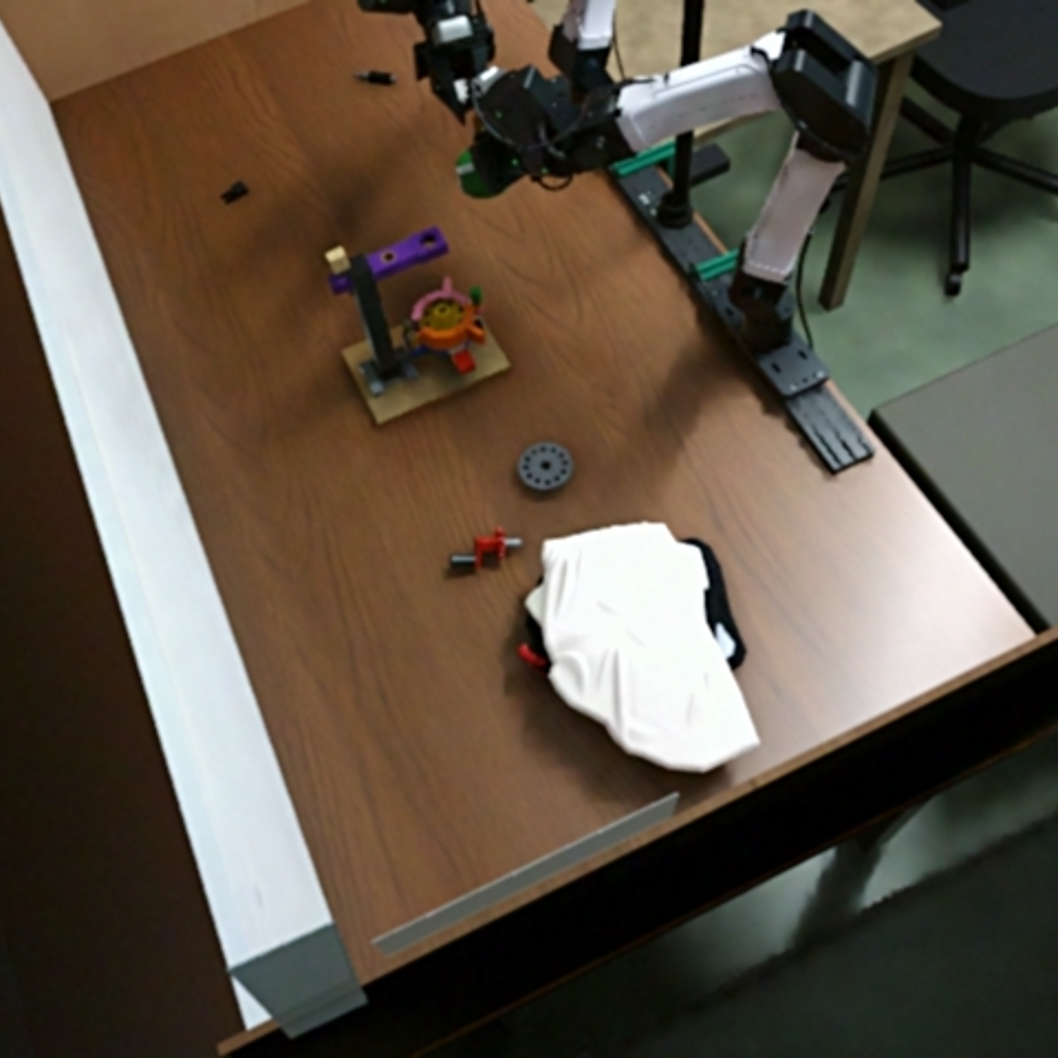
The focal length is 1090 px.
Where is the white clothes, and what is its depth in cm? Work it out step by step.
Location: (642, 591)
Opposite edges: (598, 531), (672, 768)
Apparent size = sqrt((672 - 598)^2 + (768 - 531)^2) = 248 px
Actual size: about 27.9 cm
Distance from the camera = focal length * actual size / apparent size = 1090 * 27.9 / 248 = 122.6 cm
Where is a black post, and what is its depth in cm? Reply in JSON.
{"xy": [366, 309], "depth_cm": 134.8}
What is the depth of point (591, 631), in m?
1.186
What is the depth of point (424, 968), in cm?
61.1
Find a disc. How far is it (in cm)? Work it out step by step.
Location: (541, 466)
Opposite edges: (518, 466), (572, 466)
Apparent size = 572 - 518 = 54 px
Actual size: about 6.9 cm
Distance from the camera = focal length * actual size / apparent size = 1090 * 6.9 / 54 = 139.3 cm
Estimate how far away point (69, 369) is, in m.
1.087
